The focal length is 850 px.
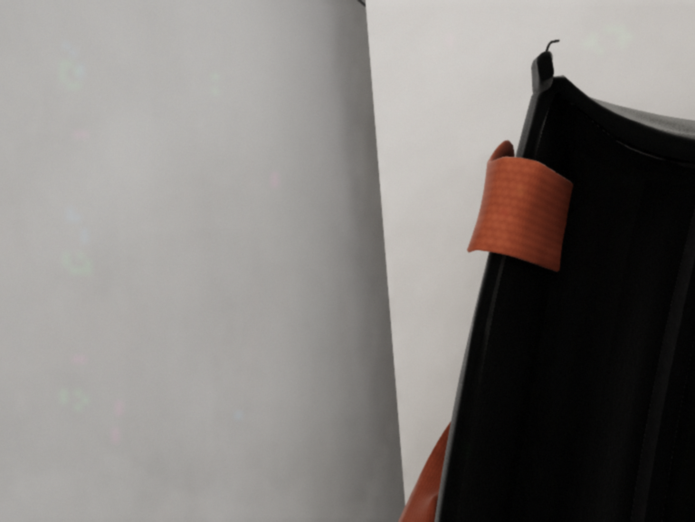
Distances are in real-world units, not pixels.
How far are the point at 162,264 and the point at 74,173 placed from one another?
5.3 centimetres

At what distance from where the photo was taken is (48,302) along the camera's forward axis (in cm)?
28.0

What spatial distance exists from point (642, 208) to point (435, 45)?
0.22 meters

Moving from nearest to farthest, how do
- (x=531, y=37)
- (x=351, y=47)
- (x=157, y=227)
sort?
(x=157, y=227)
(x=531, y=37)
(x=351, y=47)

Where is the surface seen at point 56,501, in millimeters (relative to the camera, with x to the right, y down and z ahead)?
(-92, 76, 267)

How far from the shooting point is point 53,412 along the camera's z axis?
0.895 ft

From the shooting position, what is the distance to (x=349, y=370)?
1.507ft

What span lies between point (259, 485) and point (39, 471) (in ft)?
0.40

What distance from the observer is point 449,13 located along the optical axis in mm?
432

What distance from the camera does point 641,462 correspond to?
217 mm

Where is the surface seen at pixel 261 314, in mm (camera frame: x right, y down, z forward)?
(-40, 25, 393)

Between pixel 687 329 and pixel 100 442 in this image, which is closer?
pixel 687 329

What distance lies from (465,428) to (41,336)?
0.14 metres

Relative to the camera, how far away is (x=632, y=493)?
8.74 inches

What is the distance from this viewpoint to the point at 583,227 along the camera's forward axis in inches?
10.32

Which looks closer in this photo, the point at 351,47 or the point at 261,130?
the point at 261,130

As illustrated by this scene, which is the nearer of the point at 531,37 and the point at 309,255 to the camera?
the point at 531,37

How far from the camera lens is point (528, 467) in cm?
26.9

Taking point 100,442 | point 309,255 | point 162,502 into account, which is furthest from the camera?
point 309,255

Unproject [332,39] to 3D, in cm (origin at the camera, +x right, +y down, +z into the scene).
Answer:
(-0.9, -13.4, 51.6)

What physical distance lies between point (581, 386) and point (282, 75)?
0.26 metres

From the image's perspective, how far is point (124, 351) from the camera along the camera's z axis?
1.009 ft

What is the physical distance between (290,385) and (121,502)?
4.91 inches
